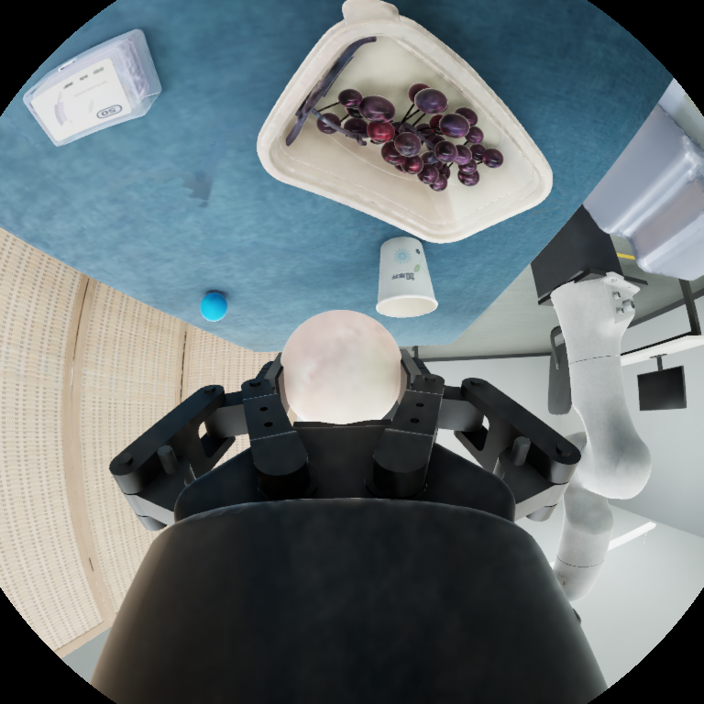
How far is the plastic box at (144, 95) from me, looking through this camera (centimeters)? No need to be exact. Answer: About 9 centimeters.
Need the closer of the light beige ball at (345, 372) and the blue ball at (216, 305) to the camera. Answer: I'd say the light beige ball.
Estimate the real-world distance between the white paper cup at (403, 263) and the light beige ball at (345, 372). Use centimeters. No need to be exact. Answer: ~23 centimeters
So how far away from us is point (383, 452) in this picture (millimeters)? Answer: Its depth is about 61 millimeters.
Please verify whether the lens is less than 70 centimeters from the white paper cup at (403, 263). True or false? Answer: true
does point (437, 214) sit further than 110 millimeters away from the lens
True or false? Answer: true
